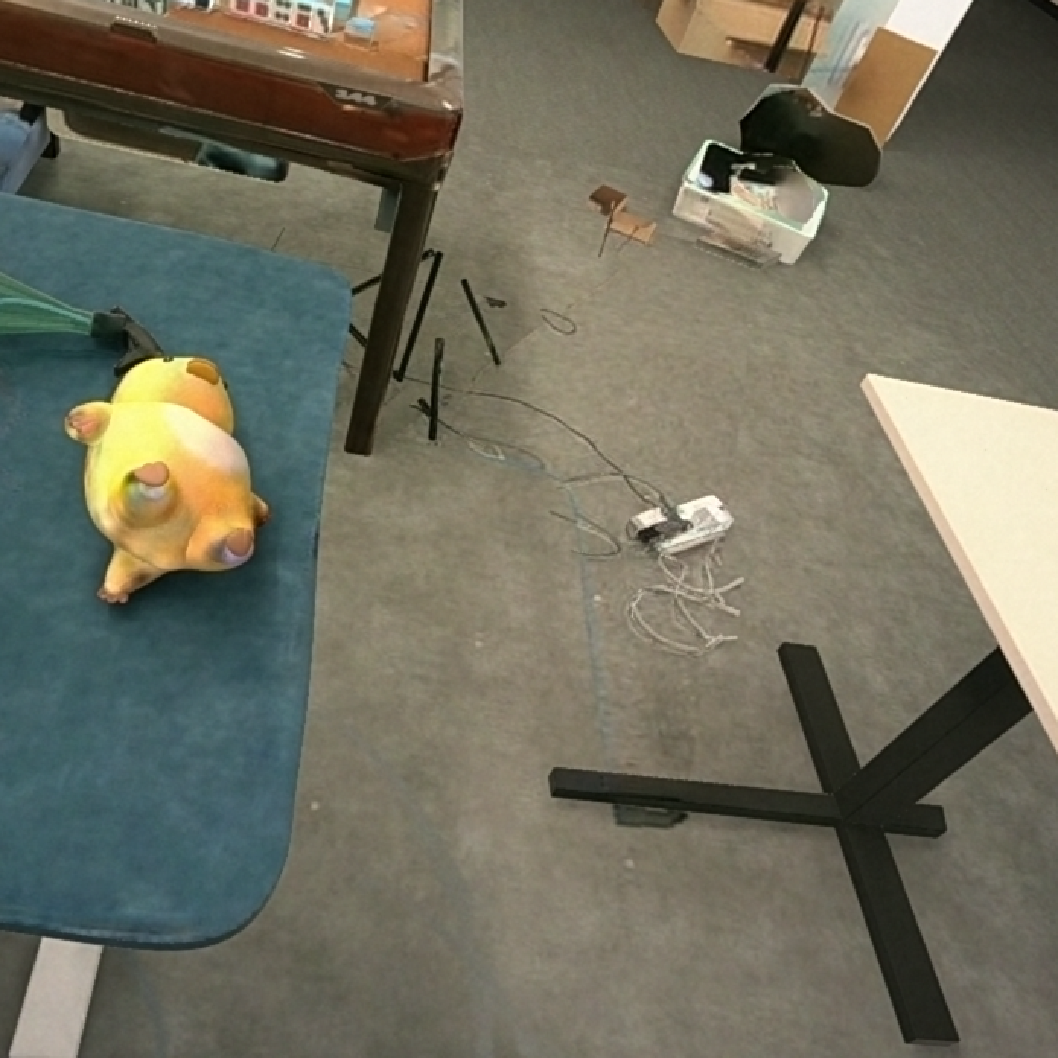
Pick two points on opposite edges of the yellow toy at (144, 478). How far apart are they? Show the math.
True size ≈ 11.0 cm
Opposite edges: (87, 497), (241, 447)
Apparent size = √((241 − 87)² + (497 − 447)²) = 162 px
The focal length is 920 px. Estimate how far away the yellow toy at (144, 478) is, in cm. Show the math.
Depth = focal length × true size ÷ apparent size = 920 × 11.0 ÷ 162 = 62.5 cm
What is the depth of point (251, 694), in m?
0.621
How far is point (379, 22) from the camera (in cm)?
157.8
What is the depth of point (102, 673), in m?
0.607
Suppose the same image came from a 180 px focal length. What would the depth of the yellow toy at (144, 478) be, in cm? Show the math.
Depth = focal length × true size ÷ apparent size = 180 × 11.0 ÷ 162 = 12.2 cm
